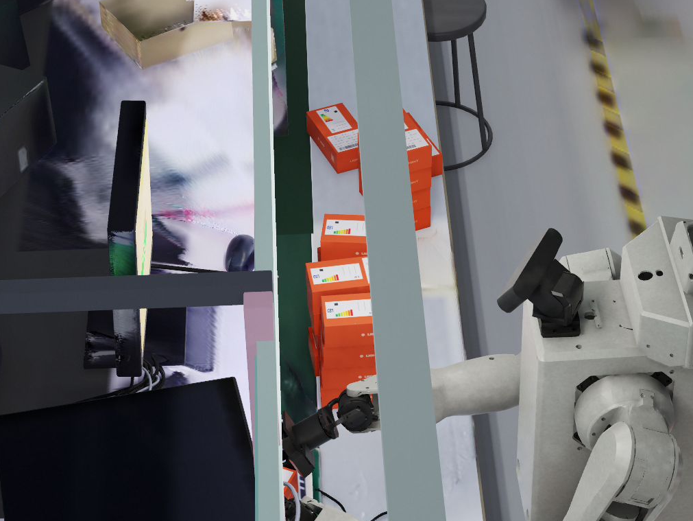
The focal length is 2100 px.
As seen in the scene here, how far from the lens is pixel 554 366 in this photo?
326.7 cm

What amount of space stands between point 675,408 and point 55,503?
98.5cm

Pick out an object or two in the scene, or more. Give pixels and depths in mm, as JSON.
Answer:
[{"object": "computer monitor", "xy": [125, 203], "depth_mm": 3484}]

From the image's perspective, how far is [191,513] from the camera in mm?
3216

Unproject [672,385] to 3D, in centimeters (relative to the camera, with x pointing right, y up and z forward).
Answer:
(51.3, -19.7, 331.5)

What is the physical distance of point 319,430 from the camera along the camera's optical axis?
385.2cm

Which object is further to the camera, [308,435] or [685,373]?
[308,435]

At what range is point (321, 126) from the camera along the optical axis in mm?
4905

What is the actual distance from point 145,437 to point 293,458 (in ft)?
1.66

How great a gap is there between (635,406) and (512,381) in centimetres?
65.2

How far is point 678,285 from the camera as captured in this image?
3249 mm

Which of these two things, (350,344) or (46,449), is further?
(350,344)

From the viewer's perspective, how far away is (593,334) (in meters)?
3.29

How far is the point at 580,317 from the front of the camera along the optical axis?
10.905 ft

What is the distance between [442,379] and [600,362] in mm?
644

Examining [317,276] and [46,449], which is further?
[317,276]

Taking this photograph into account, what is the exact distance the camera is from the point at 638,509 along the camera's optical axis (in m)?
3.28

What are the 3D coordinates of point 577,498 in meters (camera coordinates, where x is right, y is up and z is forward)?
(0.360, -0.369, 3.277)
